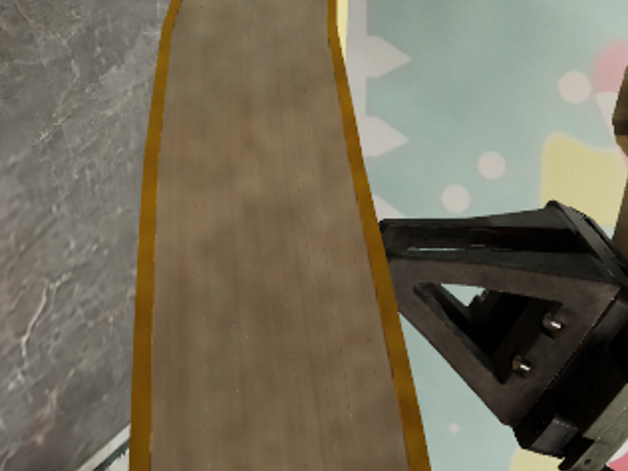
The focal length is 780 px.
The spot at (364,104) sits 582 millimeters from the camera.
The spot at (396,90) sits 570 millimeters from the camera.
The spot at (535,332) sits 264 millimeters from the camera.
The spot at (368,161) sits 594 millimeters from the camera.
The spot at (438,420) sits 635 millimeters from the camera.
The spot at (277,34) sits 70 millimeters from the camera.
